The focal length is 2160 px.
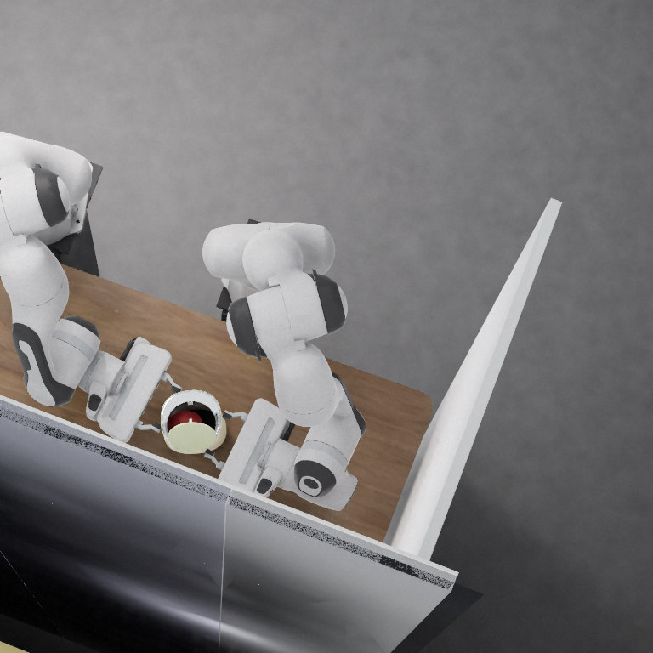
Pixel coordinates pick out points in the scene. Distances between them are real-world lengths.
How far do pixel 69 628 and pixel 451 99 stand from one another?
1.662 metres

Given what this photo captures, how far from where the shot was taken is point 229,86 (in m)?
5.342

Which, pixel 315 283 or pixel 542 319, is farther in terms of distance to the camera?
pixel 542 319

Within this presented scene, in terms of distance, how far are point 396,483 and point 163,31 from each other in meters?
1.540

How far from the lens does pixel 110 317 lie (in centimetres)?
443.4

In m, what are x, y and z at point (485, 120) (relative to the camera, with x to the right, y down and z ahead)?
(0.396, -0.512, 5.357)

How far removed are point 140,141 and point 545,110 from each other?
3.305 ft

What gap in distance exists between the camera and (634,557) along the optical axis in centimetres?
512.5

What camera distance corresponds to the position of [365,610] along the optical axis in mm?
2441

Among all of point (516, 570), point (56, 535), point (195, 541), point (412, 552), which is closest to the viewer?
point (195, 541)

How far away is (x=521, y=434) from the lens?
517.9 cm

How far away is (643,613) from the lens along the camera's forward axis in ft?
16.717

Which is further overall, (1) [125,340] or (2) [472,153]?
(2) [472,153]

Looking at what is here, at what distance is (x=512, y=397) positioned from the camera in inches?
204.67

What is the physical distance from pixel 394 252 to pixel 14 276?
1.566 meters

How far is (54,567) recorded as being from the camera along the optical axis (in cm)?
337.9

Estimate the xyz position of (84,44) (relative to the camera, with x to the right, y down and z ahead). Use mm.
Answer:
(-600, -699, 5347)
